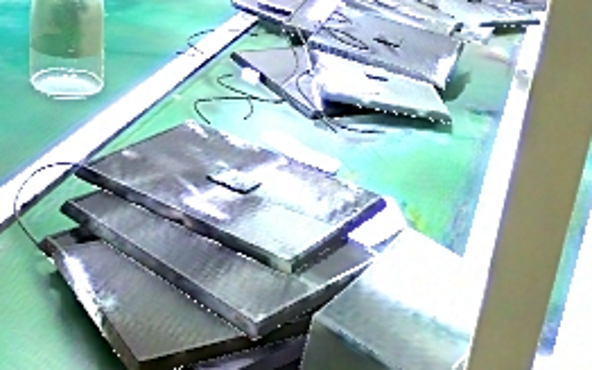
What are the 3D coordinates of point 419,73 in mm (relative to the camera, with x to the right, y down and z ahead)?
(166, -151, 1355)

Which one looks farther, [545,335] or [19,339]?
[545,335]

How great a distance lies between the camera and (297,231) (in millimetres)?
850

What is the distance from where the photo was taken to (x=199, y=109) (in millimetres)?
1218

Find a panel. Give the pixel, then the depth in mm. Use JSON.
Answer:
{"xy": [439, 57], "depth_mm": 1404}

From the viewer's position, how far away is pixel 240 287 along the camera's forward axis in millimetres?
783

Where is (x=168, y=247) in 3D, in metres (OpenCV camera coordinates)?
(-0.103, 0.049, 0.821)

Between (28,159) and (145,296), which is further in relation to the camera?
(28,159)

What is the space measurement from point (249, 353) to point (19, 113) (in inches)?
20.49

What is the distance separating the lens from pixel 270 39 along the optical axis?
1490 mm

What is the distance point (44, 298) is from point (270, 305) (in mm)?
194

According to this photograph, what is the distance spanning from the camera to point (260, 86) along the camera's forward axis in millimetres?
1311

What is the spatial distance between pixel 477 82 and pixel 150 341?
841 mm

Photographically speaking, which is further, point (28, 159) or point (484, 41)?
point (484, 41)

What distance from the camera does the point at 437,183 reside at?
1.12m

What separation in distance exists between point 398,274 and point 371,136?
441mm

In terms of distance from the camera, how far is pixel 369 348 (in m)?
0.70

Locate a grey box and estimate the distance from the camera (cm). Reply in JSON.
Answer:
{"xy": [385, 316], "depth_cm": 73.7}

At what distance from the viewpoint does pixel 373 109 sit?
50.26 inches
